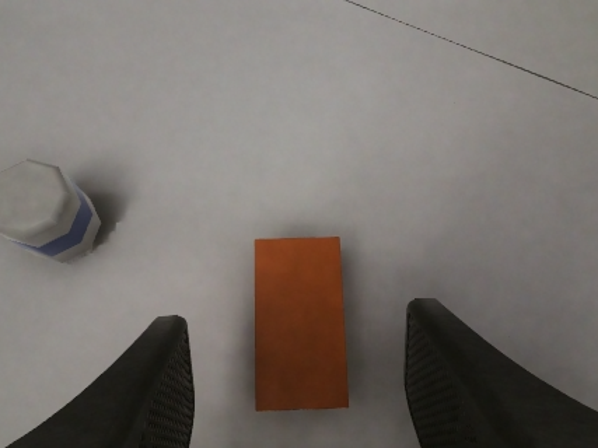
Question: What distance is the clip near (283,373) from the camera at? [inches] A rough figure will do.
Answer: 6 in.

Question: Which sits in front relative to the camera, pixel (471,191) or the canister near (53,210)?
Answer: The canister near (53,210) is closer.

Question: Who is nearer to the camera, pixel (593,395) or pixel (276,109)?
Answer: Pixel (593,395), it seems.

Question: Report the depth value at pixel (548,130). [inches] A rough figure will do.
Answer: Pixel (548,130) sits about 8 in away.

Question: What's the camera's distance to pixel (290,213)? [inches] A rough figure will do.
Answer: It's about 7 in away.

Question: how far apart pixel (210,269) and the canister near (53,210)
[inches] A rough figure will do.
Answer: Best guess: 2 in.

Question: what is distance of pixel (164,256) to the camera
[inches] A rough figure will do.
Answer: The camera is 7 in from pixel (164,256).

